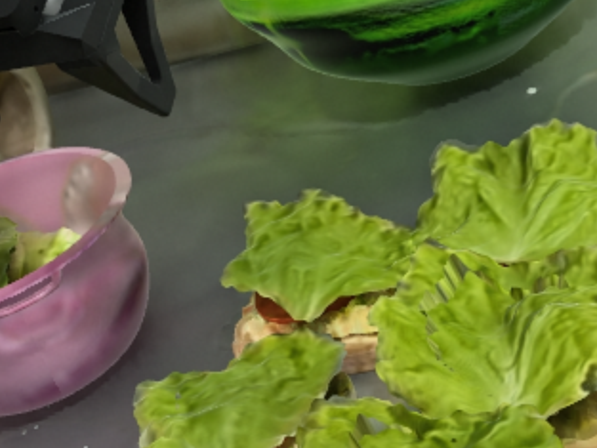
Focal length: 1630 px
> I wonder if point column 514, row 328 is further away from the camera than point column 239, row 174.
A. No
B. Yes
A
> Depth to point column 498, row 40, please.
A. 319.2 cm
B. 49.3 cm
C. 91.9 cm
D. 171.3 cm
C
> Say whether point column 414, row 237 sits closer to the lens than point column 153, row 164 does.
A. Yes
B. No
A
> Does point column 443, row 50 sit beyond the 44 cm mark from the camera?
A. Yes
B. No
A
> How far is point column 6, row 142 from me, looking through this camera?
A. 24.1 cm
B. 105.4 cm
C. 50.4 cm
B
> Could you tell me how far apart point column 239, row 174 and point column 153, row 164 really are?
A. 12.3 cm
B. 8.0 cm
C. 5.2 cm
B
